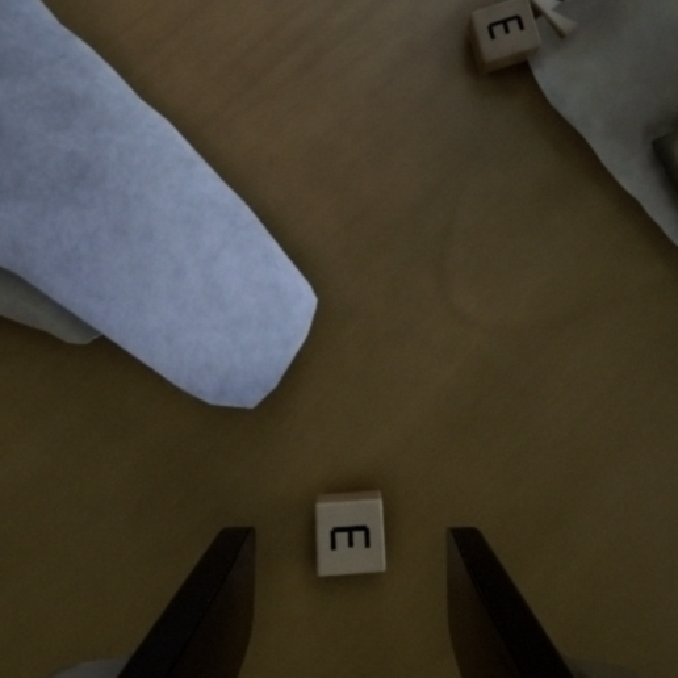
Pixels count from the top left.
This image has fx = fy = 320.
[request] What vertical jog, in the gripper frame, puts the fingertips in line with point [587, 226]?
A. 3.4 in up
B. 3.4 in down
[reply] A
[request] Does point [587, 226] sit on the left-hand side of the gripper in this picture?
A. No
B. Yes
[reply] A
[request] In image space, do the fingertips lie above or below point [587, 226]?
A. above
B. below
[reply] B
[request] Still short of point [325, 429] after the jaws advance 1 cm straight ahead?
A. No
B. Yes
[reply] B
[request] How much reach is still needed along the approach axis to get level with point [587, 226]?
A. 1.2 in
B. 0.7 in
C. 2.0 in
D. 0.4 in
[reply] A
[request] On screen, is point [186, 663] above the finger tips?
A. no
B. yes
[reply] A
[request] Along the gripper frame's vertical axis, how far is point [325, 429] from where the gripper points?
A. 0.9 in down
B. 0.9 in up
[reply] B
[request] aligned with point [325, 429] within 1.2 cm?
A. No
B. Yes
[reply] A
